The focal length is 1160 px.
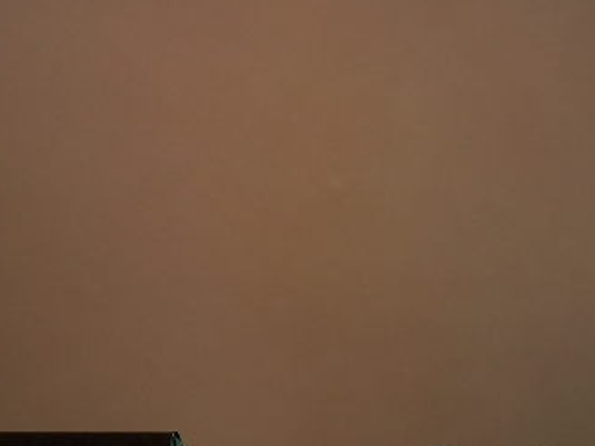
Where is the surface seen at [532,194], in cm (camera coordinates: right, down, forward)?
(3.5, -0.4, 17.1)

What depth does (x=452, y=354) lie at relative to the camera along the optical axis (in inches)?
7.41

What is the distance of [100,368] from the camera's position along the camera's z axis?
0.635ft

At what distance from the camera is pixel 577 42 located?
0.158m

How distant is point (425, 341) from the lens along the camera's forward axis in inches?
7.37

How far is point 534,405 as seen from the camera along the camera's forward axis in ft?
0.634

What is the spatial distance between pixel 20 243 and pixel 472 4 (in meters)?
0.078

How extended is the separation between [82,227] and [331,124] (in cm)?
4.2

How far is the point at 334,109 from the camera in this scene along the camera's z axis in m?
0.165

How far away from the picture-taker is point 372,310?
18.4 centimetres

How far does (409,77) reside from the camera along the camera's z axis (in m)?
0.162

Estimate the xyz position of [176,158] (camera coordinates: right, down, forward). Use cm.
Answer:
(-1.8, -0.9, 17.1)

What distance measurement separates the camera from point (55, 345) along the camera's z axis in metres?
0.191

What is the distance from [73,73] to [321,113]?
3.6 centimetres

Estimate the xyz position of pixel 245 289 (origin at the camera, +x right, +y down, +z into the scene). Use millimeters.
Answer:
(-8, 10, 183)
